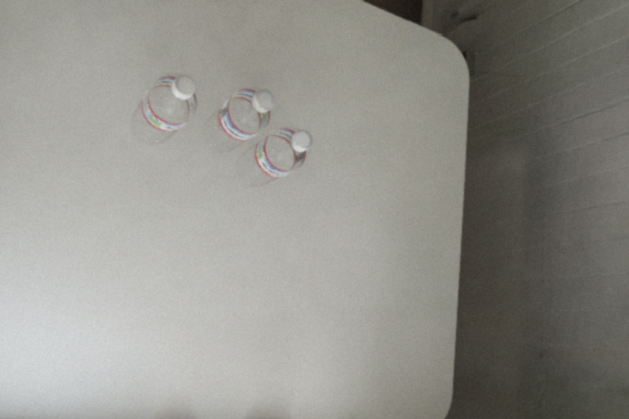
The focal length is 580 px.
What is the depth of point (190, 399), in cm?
86.2
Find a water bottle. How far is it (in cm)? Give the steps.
Location: (231, 127)
Opposite edges: (222, 104), (250, 138)
Span in the image = √((250 - 222)² + (138 - 104)²) = 44 px
True span ≈ 6.2 cm
Distance = focal length · true span / span in the image = 580 · 6.2 / 44 = 81.7 cm
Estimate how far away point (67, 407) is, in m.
0.783
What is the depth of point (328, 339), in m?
0.986
